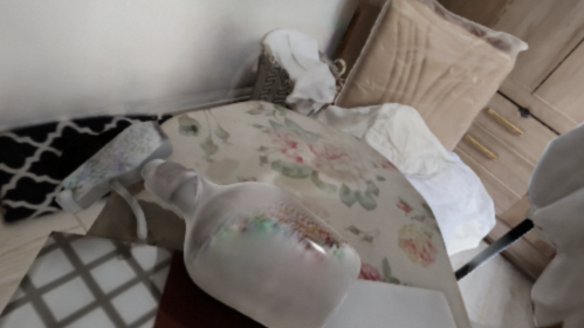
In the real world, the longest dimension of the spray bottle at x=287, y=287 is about 14.4 centimeters.
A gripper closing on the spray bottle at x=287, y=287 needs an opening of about 8.4 centimeters.
